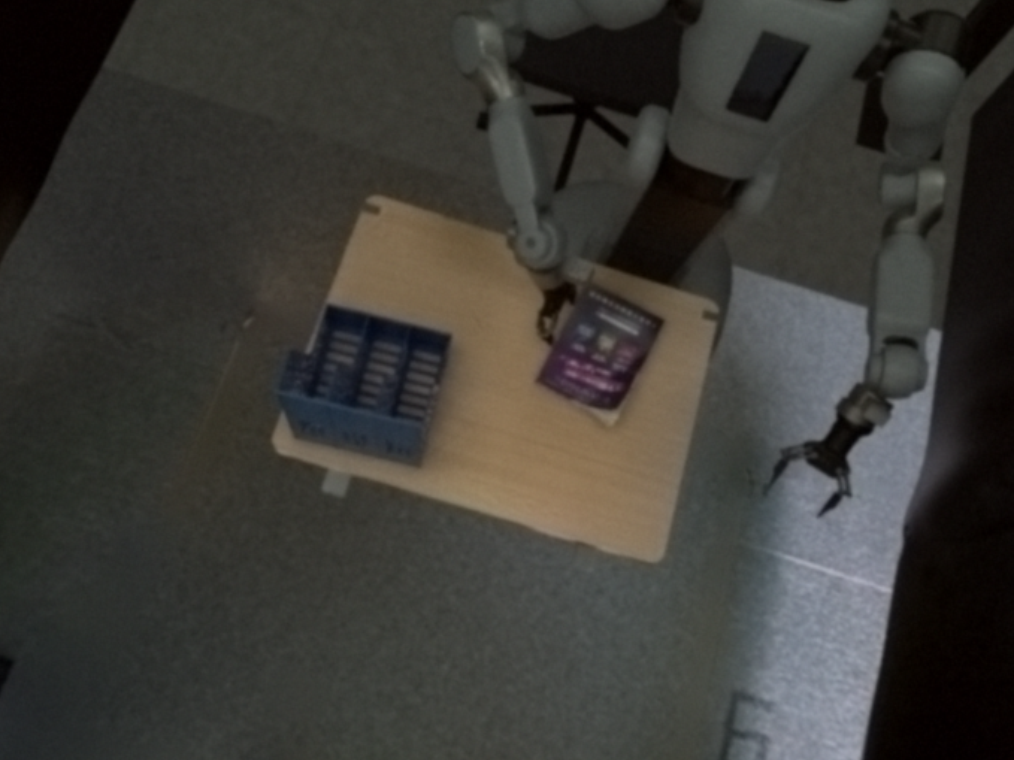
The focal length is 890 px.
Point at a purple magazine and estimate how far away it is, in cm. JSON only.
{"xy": [601, 366], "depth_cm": 184.4}
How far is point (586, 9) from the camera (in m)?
1.31
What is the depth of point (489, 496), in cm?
174.8
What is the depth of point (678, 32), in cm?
227.6
